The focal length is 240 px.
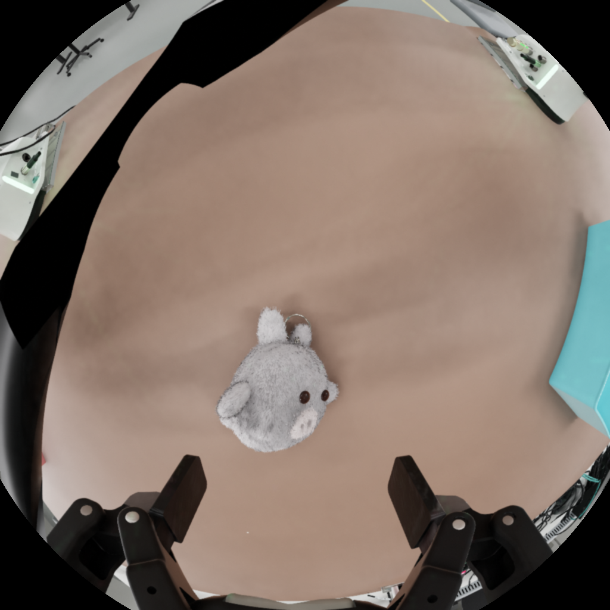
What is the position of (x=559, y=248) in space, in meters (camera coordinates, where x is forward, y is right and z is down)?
(0.205, 0.371, -0.082)

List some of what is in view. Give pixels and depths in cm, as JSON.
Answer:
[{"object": "grey plush toy", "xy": [265, 387], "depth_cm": 14.4}]

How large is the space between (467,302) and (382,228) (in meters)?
0.120

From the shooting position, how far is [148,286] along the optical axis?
0.221m

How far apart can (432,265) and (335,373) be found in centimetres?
14.2

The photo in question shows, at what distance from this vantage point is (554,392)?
0.715 ft

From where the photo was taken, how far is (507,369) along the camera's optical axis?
0.713 feet

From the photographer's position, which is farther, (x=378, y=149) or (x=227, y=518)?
(x=227, y=518)

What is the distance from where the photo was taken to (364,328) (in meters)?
0.218

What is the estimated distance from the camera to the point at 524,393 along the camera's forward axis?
0.219 meters

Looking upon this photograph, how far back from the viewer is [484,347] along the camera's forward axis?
8.53 inches

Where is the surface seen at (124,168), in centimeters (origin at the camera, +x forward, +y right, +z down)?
(21.3, -23.0, -17.3)

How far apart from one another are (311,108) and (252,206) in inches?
5.33

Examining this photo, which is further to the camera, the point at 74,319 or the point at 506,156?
the point at 74,319

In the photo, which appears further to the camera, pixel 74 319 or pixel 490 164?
pixel 74 319

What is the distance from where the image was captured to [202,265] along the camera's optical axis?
0.218m

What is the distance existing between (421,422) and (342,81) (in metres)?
0.406

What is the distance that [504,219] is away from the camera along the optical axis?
0.207 m
